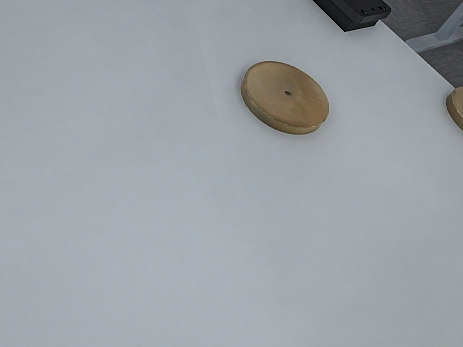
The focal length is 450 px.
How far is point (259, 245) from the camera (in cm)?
34.2
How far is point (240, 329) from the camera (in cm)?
29.8
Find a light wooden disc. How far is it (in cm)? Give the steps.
Location: (281, 89)
Opposite edges: (244, 77), (325, 118)
Size in pixels = √((325 - 244)² + (118 - 77)²) = 91 px
True size ≈ 8.9 cm
Depth = focal length × true size / size in pixels = 450 × 8.9 / 91 = 44.0 cm
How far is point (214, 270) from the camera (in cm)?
31.8
